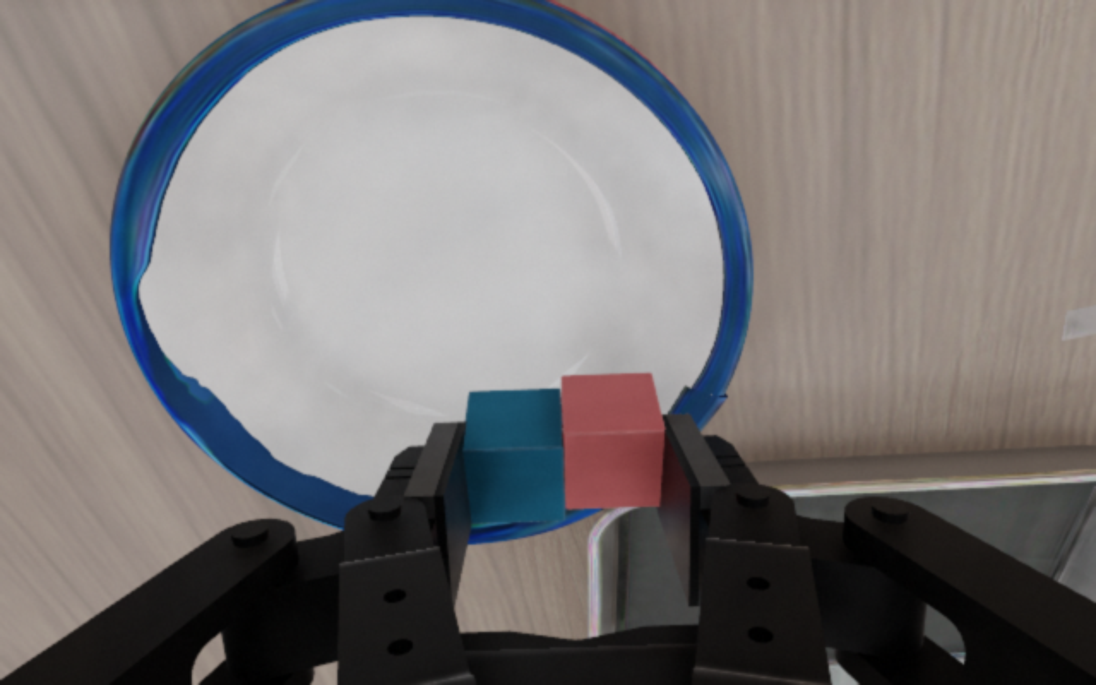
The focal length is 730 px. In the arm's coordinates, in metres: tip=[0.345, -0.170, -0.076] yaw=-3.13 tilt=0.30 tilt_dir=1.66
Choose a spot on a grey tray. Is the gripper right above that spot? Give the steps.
Grey tray: at (908, 464)
Where the gripper would land: (559, 421)
Gap right in the picture ≈ 0.114 m
Gap up in the picture ≈ -0.060 m
Picture right, in the arm's axes = (cos(yaw), sin(yaw)) = (cos(-3.13), sin(-3.13)) = (-1.000, -0.012)
Picture up, in the arm's axes = (-sin(yaw), cos(yaw)) = (0.012, -1.000)
Move = gap right × picture right + gap up × picture up = 0.114 × (-1.000, -0.012) + (-0.060) × (0.012, -1.000) = (-0.115, 0.059) m
New position = tip + move = (0.345, -0.170) + (-0.115, 0.059) = (0.230, -0.111) m
Length of the move = √((-0.115)² + 0.059²) = 0.129 m
Lined up (within 0.02 m)? 0.129 ≥ 0.02, so no
